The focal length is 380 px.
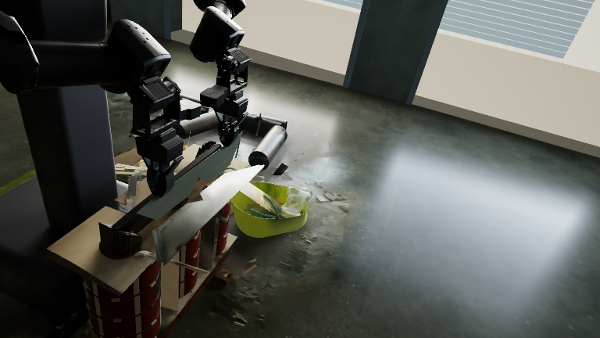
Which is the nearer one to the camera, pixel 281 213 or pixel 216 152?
pixel 216 152

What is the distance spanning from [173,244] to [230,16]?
0.68 metres

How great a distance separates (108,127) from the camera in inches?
43.36

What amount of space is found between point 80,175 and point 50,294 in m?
0.34

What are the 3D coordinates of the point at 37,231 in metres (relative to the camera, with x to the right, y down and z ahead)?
(-0.804, 0.190, 1.158)

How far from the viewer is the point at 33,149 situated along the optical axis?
39.79 inches

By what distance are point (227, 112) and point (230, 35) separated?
203mm

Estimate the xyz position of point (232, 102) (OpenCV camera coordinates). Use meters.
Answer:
(-0.181, -0.179, 1.012)

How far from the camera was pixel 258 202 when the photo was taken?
170.4 cm

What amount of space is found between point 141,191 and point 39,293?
393 millimetres

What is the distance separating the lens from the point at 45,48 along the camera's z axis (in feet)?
1.93

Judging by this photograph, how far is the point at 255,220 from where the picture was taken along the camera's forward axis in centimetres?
160.7

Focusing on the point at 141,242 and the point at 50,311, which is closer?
the point at 141,242

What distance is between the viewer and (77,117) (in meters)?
0.98

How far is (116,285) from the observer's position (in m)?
0.84

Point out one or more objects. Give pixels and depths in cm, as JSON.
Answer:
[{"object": "cream board", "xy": [83, 248], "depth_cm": 89.9}, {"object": "dark curved block", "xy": [113, 240], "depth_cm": 87.4}, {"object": "grey metal sheet", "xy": [156, 206], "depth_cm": 87.0}, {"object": "translucent plastic bag", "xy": [296, 203], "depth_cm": 169.4}]

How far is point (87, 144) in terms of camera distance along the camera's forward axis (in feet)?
3.42

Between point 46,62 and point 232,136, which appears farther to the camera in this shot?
point 232,136
